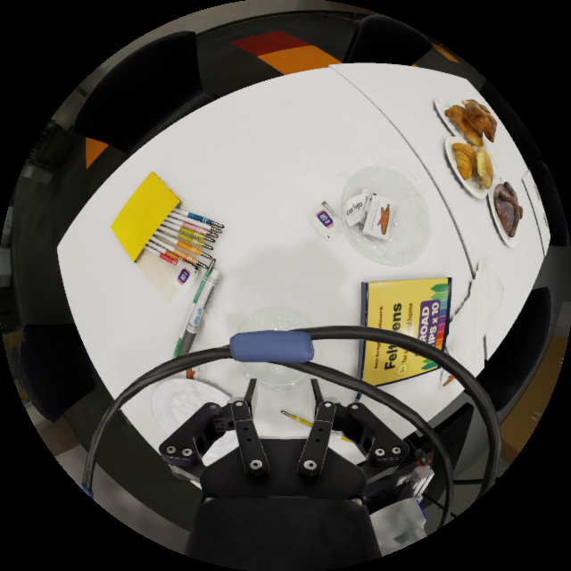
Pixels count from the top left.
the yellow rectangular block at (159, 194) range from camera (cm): 23.4
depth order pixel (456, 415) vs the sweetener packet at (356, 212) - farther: pixel (456, 415)
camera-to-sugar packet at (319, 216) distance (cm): 24.4
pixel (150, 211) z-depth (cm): 23.6
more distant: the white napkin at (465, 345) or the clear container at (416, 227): white napkin
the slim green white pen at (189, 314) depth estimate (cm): 24.7
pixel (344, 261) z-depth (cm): 25.3
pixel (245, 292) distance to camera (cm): 25.4
